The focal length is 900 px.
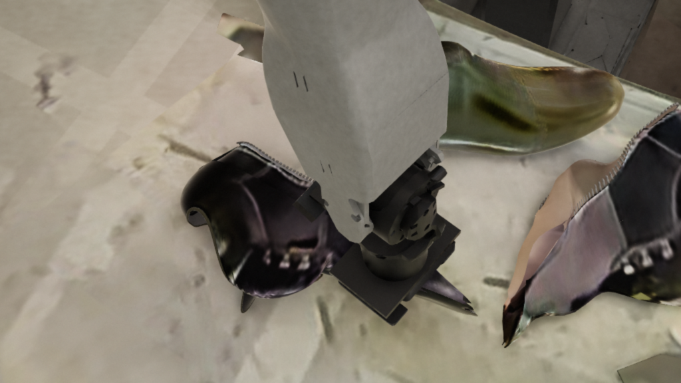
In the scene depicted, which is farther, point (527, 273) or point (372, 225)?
point (527, 273)

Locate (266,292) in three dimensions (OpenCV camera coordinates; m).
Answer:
(-0.071, 0.097, 0.869)

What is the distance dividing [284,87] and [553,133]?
0.417 meters

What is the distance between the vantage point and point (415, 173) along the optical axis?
66.2cm

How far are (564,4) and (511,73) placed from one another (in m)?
0.635

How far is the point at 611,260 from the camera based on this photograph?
88.7cm

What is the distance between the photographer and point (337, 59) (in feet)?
1.765

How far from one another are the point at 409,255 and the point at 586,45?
0.934m

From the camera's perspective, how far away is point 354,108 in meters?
0.551

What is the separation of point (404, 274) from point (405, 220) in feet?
0.383

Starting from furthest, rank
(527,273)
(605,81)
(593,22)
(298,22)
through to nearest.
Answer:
(593,22)
(605,81)
(527,273)
(298,22)

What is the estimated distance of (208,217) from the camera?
2.898 feet

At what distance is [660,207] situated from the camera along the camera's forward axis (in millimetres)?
888

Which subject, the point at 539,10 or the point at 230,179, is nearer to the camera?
the point at 230,179

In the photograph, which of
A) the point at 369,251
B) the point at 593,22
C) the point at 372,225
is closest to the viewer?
the point at 372,225

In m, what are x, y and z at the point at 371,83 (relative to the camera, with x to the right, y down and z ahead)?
(0.019, -0.066, 0.551)

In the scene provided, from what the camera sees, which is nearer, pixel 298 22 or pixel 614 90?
pixel 298 22

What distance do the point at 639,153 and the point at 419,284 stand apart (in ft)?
0.919

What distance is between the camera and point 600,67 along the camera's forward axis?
1505mm

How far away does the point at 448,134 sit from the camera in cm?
93.1

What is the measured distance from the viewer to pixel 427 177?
65.8cm

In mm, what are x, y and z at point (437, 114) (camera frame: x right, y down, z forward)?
(67, -53, 621)
